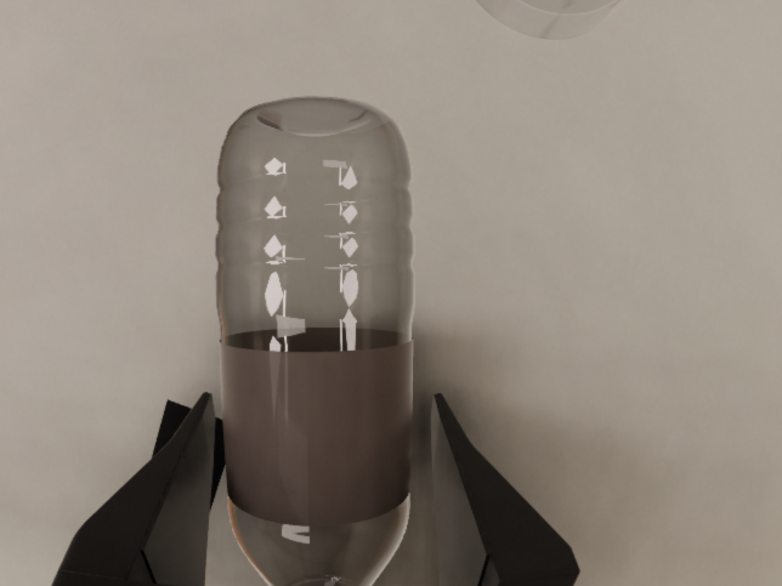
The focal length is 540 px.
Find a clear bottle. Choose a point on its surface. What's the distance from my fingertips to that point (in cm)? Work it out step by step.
Where the fingertips would meet: at (322, 407), depth ~ 18.1 cm
Clear bottle: at (324, 256), depth ~ 12.9 cm
Forward = object depth - fingertip depth = 12.9 - 18.1 = -5.2 cm
Right of the fingertips ~ 0.3 cm
Down from the fingertips ~ -4.4 cm
Straight-line distance = sqrt(forward**2 + right**2 + down**2) = sqrt((-5.2)**2 + 0.3**2 + (-4.4)**2) = 6.8 cm
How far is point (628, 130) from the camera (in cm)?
17.8
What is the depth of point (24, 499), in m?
0.20
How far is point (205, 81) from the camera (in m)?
0.18
